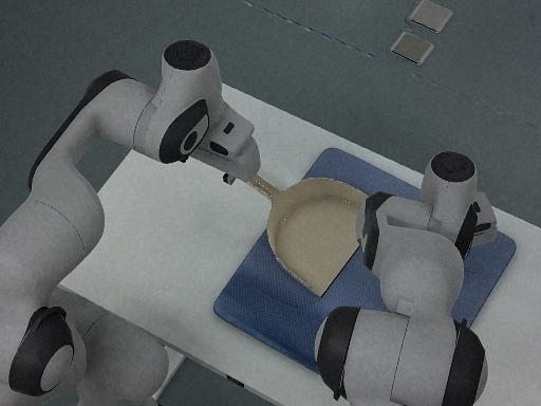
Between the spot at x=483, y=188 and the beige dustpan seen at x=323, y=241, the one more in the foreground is the beige dustpan seen at x=323, y=241.
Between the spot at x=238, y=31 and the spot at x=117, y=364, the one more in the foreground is the spot at x=117, y=364.
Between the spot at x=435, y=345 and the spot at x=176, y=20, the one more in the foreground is the spot at x=435, y=345.
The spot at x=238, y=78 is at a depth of 3.35 m.
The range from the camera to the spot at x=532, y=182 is 3.14 m.
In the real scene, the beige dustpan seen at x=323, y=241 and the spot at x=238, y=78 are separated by 1.26 m, point to point.
